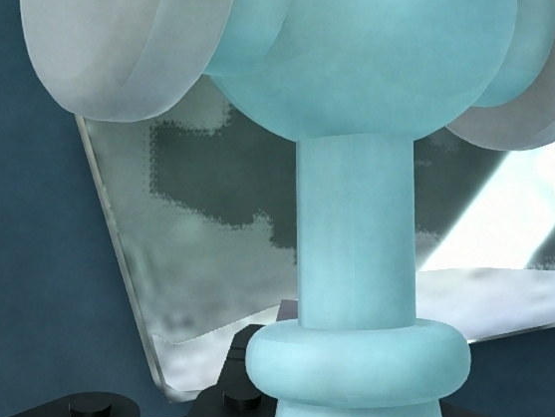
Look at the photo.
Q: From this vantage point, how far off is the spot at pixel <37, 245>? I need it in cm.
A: approximately 21.8 cm
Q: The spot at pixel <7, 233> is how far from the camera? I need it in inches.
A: approximately 8.6 in
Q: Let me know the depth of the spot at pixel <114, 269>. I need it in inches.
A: approximately 8.6 in
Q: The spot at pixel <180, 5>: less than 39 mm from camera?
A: no
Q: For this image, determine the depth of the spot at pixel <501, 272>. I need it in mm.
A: approximately 194 mm
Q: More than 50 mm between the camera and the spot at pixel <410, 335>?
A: yes
